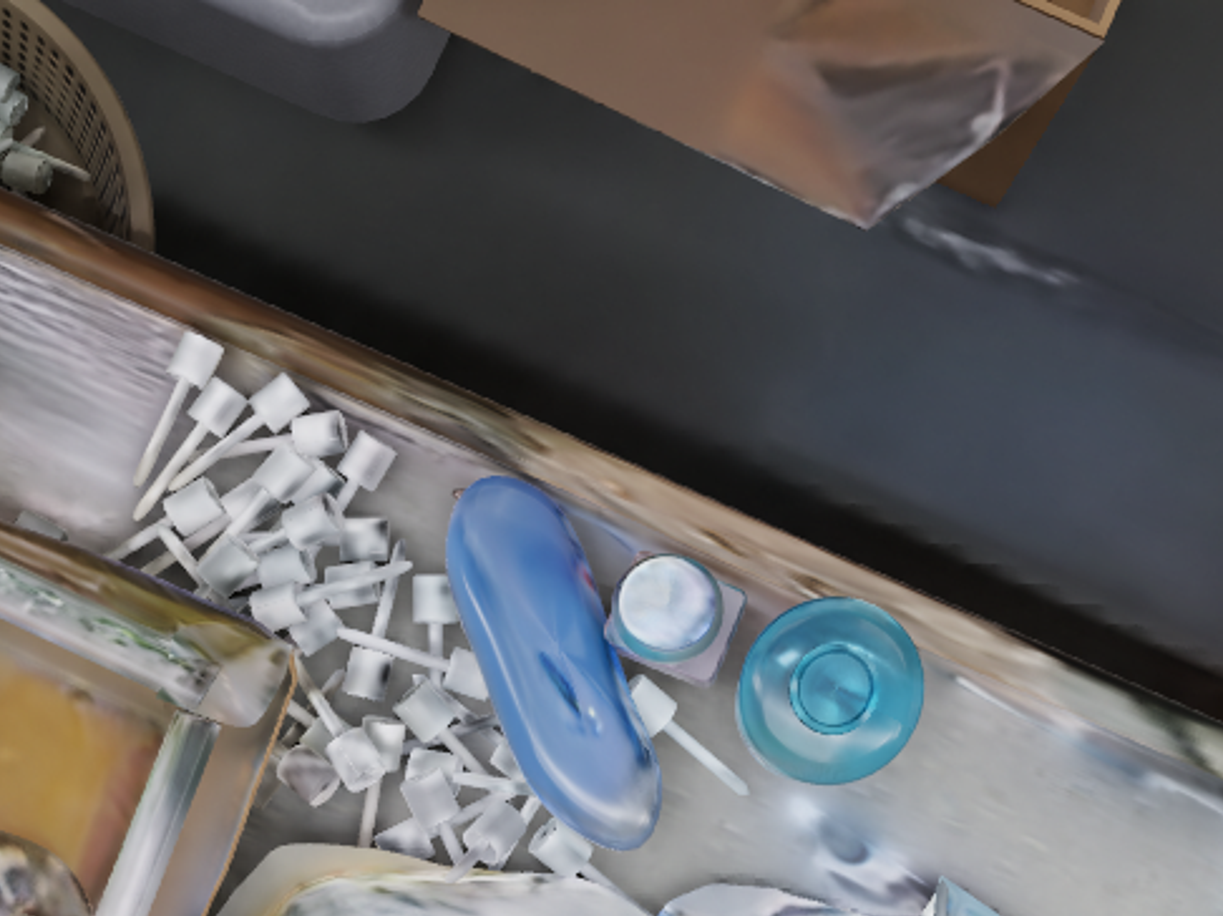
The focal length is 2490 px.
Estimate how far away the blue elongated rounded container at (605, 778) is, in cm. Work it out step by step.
Real size ≈ 17.7 cm
Edge pixels: (484, 478), (615, 850)
Apparent size = √((615 - 484)² + (850 - 478)²) = 394 px
Distance = focal length × real size / apparent size = 2490 × 17.7 / 394 = 111.9 cm
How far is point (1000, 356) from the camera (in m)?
1.864
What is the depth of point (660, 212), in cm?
186.1
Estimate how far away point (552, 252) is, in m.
1.855
